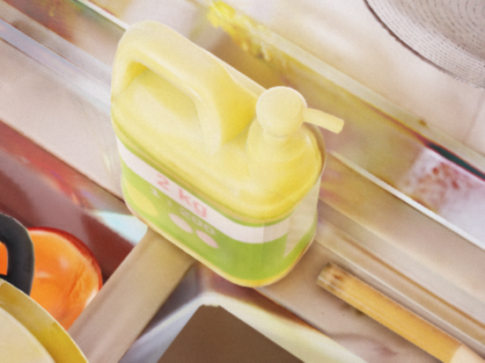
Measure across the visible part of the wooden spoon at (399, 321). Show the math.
Physical size ≈ 1.9 cm
Edges: (394, 331), (407, 309)
Size in pixels = sqrt((407 - 394)^2 + (331 - 309)^2) = 26 px
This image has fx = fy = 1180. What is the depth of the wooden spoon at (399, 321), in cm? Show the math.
Distance from the camera = focal length * physical size / size in pixels = 1180 * 1.9 / 26 = 86.2 cm
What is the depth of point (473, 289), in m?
0.895
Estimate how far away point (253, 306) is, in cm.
96.6
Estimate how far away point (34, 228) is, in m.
1.038
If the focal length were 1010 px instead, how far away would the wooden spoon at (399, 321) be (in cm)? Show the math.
Distance from the camera = focal length * physical size / size in pixels = 1010 * 1.9 / 26 = 73.8 cm
